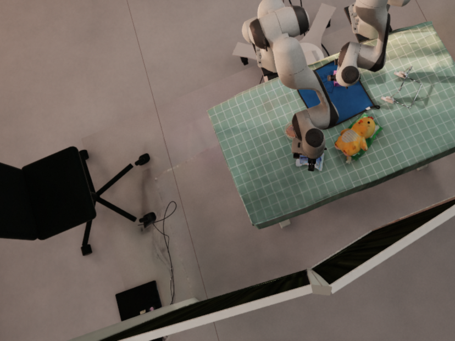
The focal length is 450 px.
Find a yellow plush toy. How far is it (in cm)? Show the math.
Location: (353, 141)
Edge pixels: (341, 150), (375, 124)
Span in the image = √((375 − 341)² + (150 − 124)²) = 43 px
True span ≈ 19.1 cm
Depth = focal length × true span ÷ span in the image = 450 × 19.1 ÷ 43 = 199.9 cm
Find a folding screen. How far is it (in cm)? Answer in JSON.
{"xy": [360, 260], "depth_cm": 118.0}
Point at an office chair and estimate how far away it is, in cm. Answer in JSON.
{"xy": [20, 199], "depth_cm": 236.8}
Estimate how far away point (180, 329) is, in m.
0.940
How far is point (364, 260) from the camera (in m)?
1.116
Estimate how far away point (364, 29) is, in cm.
217.0
